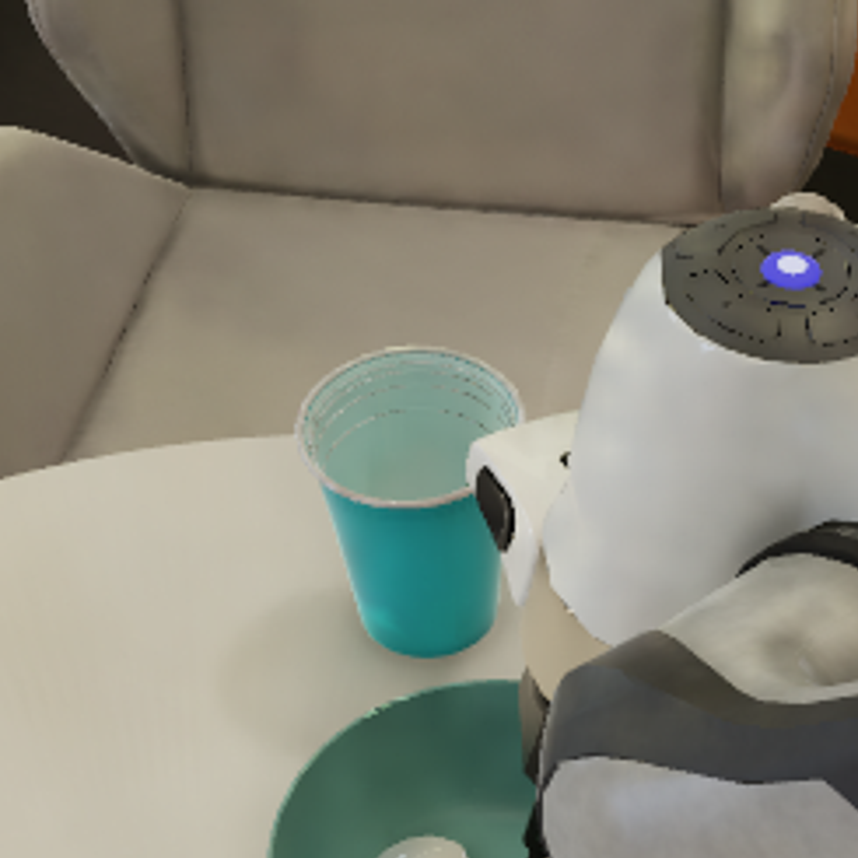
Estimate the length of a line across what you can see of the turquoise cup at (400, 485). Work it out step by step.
Real span ≈ 13.5 cm
Edge pixels: (379, 644), (420, 346)
Apparent span = √((420 − 379)² + (644 − 346)²) = 301 px
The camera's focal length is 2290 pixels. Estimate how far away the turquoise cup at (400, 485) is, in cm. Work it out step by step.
Depth = focal length × real span ÷ apparent span = 2290 × 13.5 ÷ 301 = 102.7 cm
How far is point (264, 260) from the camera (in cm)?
164.3
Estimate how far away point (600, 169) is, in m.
1.621
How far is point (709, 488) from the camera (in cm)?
63.5
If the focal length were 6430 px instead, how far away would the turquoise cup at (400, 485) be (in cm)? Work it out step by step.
Depth = focal length × real span ÷ apparent span = 6430 × 13.5 ÷ 301 = 288.4 cm
